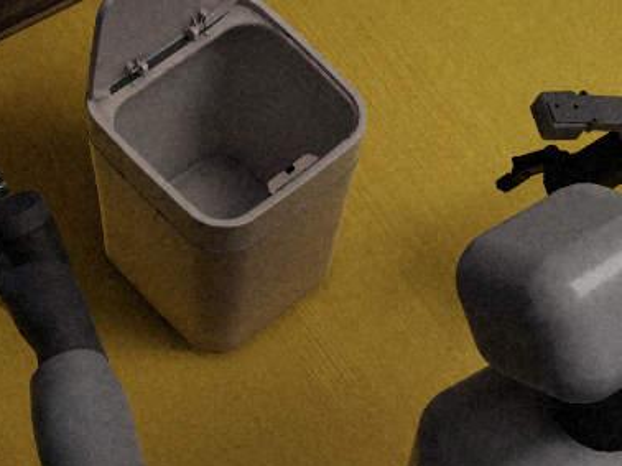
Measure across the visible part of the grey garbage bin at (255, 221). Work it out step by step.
Real size: about 25.8 cm
Opposite edges: (95, 177), (353, 177)
Size in pixels = 353 - 95 = 258 px
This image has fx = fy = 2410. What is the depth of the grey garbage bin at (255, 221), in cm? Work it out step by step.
Depth = focal length * real size / size in pixels = 2410 * 25.8 / 258 = 241.0 cm
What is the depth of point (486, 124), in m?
2.678
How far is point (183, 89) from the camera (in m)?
2.492
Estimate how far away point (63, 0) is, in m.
2.745
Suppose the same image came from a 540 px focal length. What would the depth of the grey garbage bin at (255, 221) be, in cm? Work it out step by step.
Depth = focal length * real size / size in pixels = 540 * 25.8 / 258 = 54.0 cm
